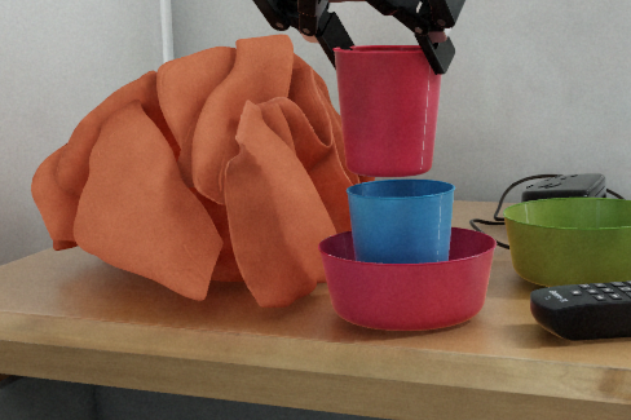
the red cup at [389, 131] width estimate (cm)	6.3
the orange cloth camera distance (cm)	94.1
